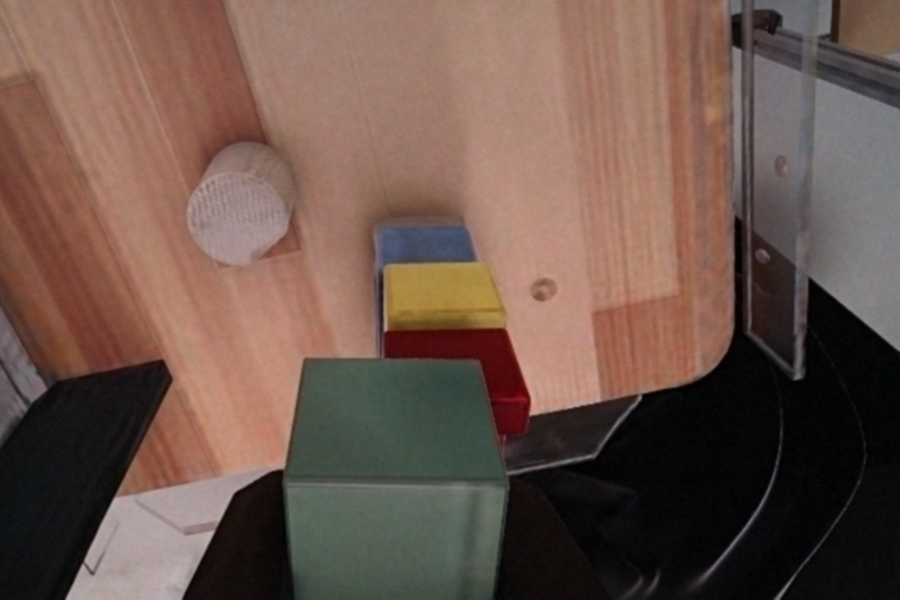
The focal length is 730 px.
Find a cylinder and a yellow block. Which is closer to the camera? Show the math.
Cylinder: at (247, 206), depth ≈ 20.2 cm
Yellow block: at (403, 289), depth ≈ 18.0 cm
Comparison: 18.0 < 20.2
Closer: yellow block
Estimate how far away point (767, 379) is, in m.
0.371
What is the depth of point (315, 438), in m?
0.098
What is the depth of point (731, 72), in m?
0.214
